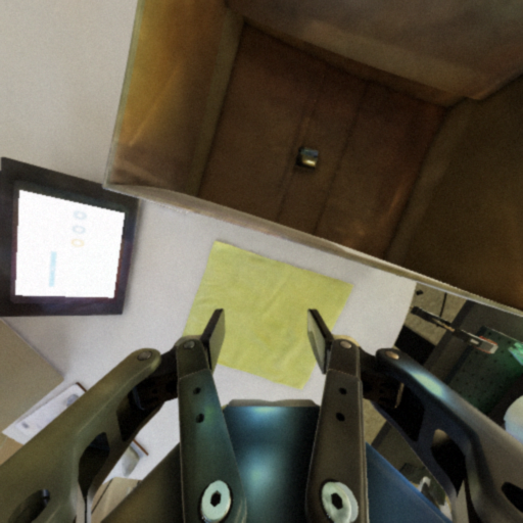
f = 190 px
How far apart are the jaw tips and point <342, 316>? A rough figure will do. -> 41 cm
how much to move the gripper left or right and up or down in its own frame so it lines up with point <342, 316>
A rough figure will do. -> right by 21 cm, then down by 18 cm
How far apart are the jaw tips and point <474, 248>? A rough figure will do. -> 32 cm
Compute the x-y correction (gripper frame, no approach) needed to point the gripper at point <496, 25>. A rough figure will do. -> right by 29 cm, then up by 30 cm
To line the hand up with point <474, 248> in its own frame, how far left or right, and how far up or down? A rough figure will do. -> right by 29 cm, then up by 3 cm
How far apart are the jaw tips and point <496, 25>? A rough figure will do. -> 45 cm
